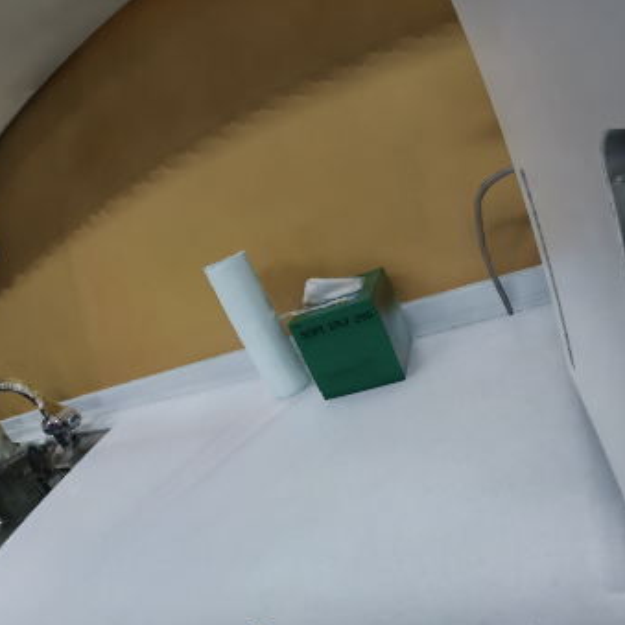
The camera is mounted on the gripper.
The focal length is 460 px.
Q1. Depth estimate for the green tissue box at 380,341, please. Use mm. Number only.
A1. 541

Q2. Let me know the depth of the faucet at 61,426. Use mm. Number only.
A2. 920

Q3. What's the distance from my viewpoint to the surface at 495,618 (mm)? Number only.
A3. 221

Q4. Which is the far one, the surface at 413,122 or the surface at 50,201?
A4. surface at 50,201

